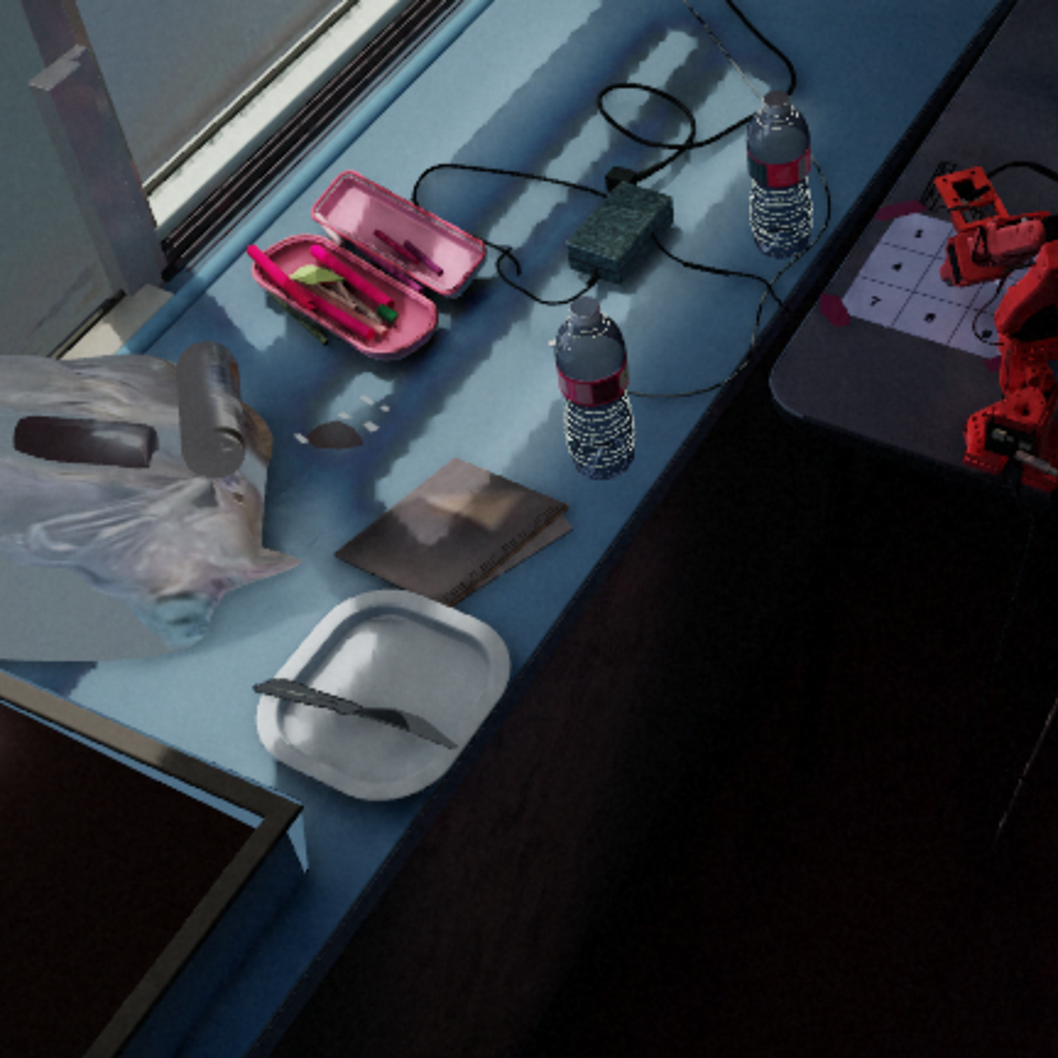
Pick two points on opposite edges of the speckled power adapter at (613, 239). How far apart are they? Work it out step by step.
Actual size ≈ 12.8 cm
Edges: (583, 273), (658, 191)
Apparent size = √((658 − 583)² + (273 − 191)²) = 111 px
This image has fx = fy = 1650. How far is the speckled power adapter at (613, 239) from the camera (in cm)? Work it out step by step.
Distance = focal length × actual size ÷ apparent size = 1650 × 12.8 ÷ 111 = 190.3 cm
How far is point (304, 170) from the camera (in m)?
1.93
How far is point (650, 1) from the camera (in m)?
2.13
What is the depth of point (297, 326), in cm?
177.0
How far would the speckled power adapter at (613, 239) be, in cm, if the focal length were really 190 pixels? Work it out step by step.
Distance = focal length × actual size ÷ apparent size = 190 × 12.8 ÷ 111 = 21.9 cm
